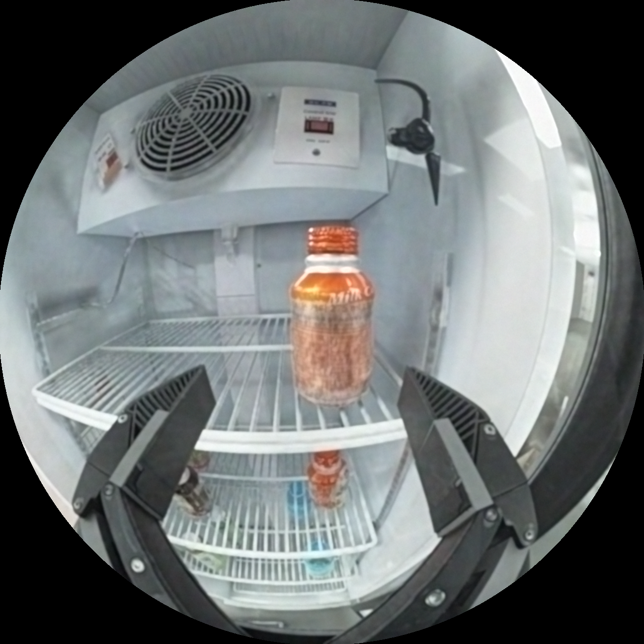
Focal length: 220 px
(1) In the image, to point at the orange capped bottle located at (340, 323), up or down for the end effector?
Solution: up
(2) Measured only along the gripper's pointing direction, how far away from the fingertips is the orange capped bottle located at (340, 323)? (in centimetres)
Solution: 2.5cm
(3) Which is closest to the gripper fingers — point (368, 350) or point (256, 403)?
Solution: point (368, 350)
(4) How far do I shift left or right to line up with the orange capped bottle located at (340, 323)? (in centimetres)
Solution: right by 2.1cm
